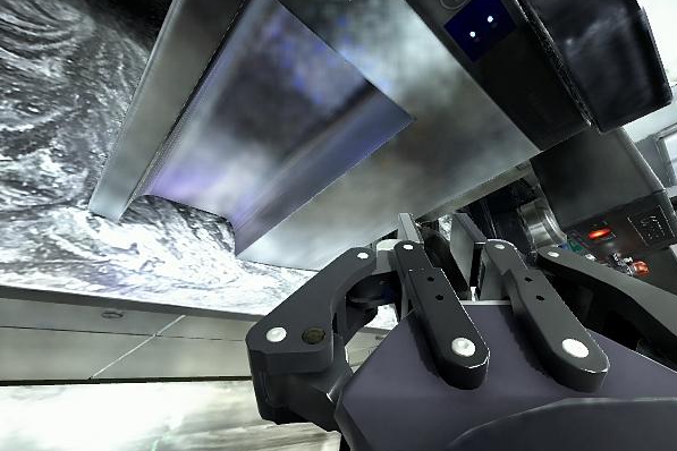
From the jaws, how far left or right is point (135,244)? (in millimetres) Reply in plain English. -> To be in line with point (135,244), the fingertips should slide 298mm to the left.
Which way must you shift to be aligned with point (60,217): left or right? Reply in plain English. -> With the gripper as reference, point (60,217) sits to the left.
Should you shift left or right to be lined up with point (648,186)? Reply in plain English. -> To line up with point (648,186), the gripper must shift right.
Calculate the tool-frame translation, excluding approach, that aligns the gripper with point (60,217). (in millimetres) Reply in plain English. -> In the gripper's own frame, pointing the fingers straight at point (60,217) calls for a shift of 349mm to the left and 51mm down.
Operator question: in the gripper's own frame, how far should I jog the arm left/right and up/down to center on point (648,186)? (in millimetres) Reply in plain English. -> The in-plane displacement from the gripper axis to point (648,186) amounts to 282mm to the right and 30mm down.
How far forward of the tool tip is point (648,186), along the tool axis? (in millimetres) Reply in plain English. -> The approach depth from the fingertips to point (648,186) is about 190mm.
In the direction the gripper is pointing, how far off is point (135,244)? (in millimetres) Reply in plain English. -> Depth-wise, along the approach, point (135,244) lies in front of the fingers by 165mm.
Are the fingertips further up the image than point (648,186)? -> No.
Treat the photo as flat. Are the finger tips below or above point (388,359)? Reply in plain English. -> The finger tips appear above point (388,359) in the photo.
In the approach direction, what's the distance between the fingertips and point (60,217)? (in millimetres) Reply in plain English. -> The gripper's remaining advance to be level with point (60,217) is 142mm.
